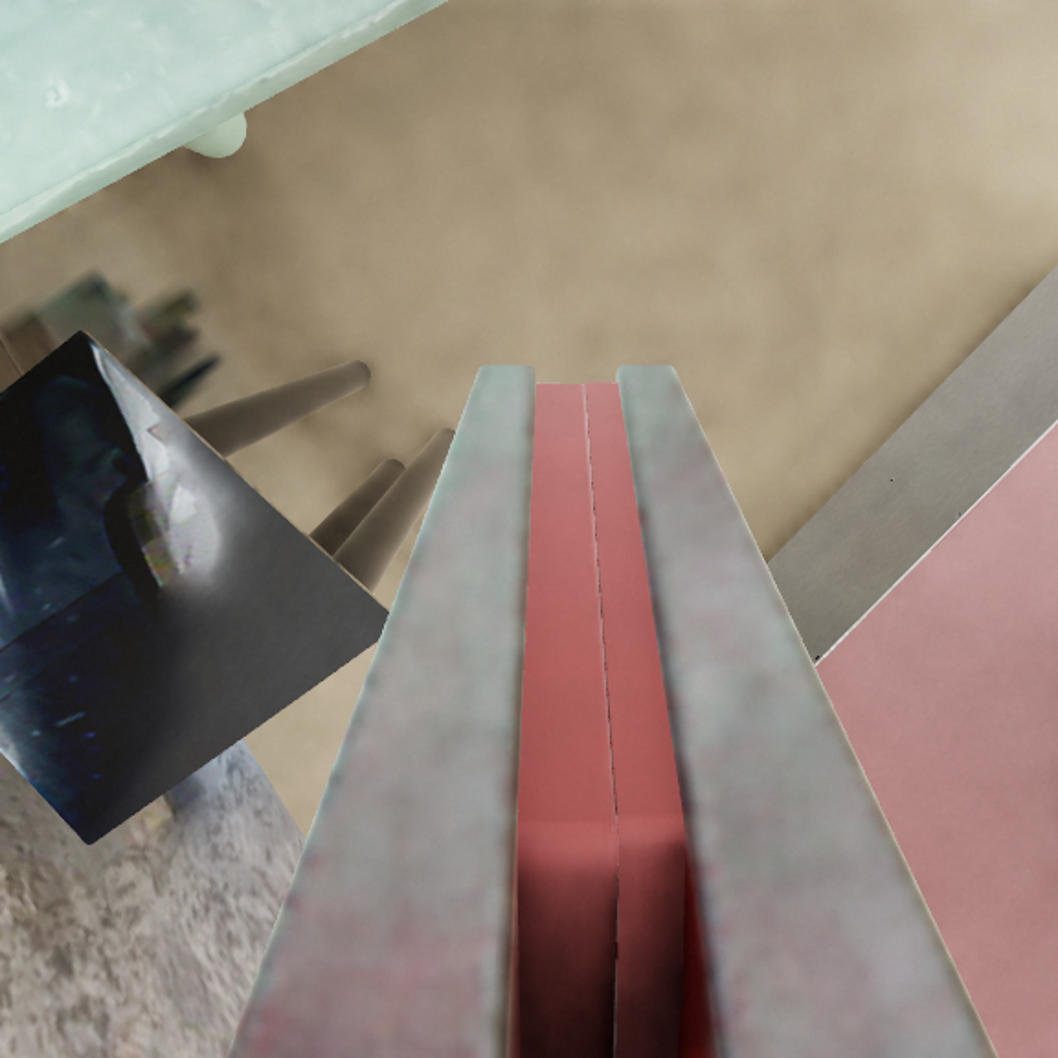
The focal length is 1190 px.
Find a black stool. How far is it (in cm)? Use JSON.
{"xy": [105, 649], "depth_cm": 41.4}
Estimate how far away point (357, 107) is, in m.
1.008
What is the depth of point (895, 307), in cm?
106.0
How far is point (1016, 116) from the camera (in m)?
1.033
